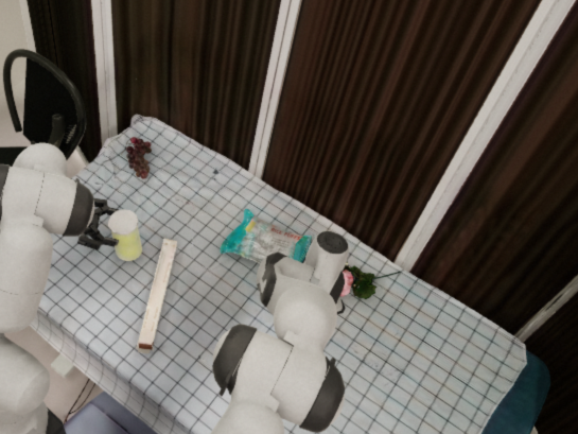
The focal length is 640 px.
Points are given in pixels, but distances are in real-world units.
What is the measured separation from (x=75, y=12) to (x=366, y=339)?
137.0 cm

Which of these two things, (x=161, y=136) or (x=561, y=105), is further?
(x=161, y=136)

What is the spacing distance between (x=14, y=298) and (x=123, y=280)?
64.7 centimetres

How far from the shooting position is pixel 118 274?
1.738 meters

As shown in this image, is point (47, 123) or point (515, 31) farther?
point (47, 123)

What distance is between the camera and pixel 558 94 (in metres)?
1.459

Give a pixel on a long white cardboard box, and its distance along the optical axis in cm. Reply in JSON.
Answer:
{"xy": [155, 298], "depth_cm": 168.7}

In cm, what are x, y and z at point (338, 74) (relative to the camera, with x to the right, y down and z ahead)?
(12.5, -36.6, 167.4)

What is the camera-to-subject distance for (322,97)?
1753 mm

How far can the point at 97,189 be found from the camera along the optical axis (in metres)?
1.891

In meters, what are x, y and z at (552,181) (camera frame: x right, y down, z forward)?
(0.640, -0.089, 1.692)

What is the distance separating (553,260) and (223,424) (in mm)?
1319

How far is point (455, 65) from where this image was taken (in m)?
1.498

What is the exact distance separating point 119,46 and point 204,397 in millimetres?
1123

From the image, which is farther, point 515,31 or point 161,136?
point 161,136

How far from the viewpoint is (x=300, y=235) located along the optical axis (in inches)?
75.61

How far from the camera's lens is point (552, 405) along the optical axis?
7.385ft

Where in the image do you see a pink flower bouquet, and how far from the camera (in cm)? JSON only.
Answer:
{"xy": [364, 293], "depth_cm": 179.6}

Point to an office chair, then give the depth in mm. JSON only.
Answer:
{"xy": [50, 104], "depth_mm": 2042}

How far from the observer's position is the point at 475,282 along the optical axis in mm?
2094
